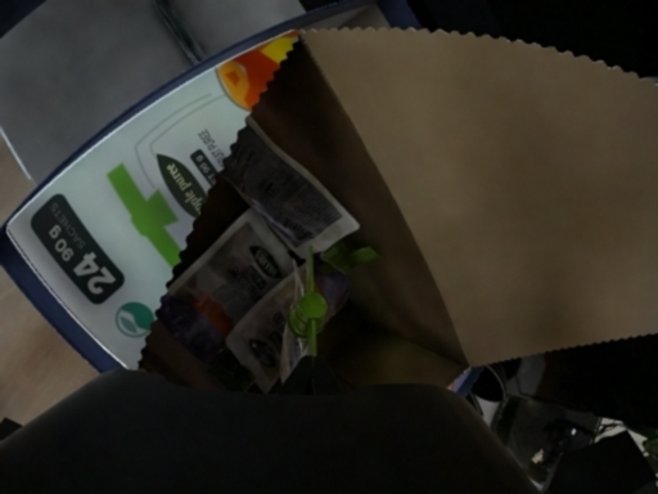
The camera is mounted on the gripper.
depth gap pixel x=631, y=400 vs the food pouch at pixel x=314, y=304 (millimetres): 142
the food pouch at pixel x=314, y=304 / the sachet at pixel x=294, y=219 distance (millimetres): 83
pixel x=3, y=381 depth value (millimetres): 495
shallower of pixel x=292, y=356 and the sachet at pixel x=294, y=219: pixel x=292, y=356
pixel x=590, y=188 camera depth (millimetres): 98
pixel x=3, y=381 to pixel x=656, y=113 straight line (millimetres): 1060
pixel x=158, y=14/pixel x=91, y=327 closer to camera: pixel x=91, y=327
